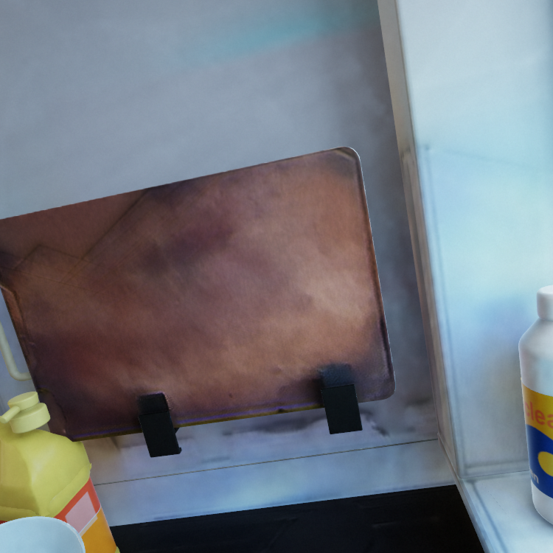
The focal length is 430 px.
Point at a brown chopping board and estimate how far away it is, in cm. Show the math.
Pixel: (219, 312)
Edges: (162, 184), (201, 424)
Size in pixels = sqrt((201 - 162)**2 + (424 - 184)**2) = 243 px
Physical size ~ 24.7 cm
Depth = focal length * physical size / size in pixels = 430 * 24.7 / 243 = 43.7 cm
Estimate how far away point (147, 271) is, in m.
0.422
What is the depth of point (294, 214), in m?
0.397
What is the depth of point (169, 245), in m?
0.414
